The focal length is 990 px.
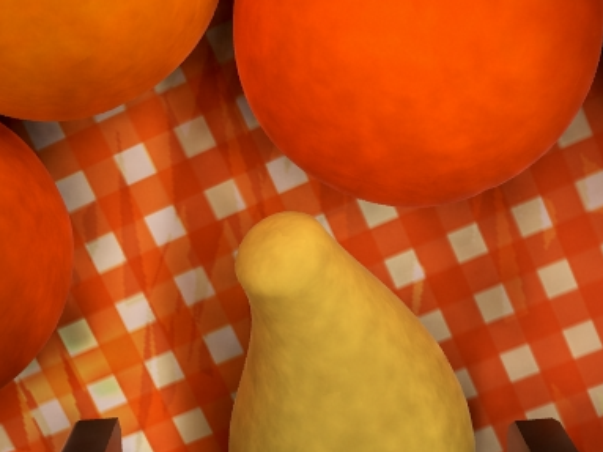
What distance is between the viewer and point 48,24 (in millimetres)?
107

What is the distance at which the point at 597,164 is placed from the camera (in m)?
0.150

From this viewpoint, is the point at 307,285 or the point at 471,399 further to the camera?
the point at 471,399

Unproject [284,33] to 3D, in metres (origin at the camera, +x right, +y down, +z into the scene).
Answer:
(-0.002, -0.021, 0.109)

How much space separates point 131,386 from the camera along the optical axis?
6.40 inches

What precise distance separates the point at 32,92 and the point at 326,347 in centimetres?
4.6

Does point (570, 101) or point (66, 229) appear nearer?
point (570, 101)

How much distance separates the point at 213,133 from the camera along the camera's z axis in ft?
0.498

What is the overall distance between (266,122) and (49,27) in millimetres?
28

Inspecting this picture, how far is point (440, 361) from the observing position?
5.14 inches

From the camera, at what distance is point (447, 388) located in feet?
0.426

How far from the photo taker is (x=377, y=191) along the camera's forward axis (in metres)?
0.118

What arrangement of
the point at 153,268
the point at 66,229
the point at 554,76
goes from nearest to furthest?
the point at 554,76
the point at 66,229
the point at 153,268

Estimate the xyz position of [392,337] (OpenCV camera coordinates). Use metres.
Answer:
(0.011, 0.014, 0.123)

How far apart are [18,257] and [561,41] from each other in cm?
7.0

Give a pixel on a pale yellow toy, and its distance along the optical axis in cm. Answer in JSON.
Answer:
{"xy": [317, 388], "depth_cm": 12.0}

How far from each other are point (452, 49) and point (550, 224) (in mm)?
58

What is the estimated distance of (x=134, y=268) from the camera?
0.517ft
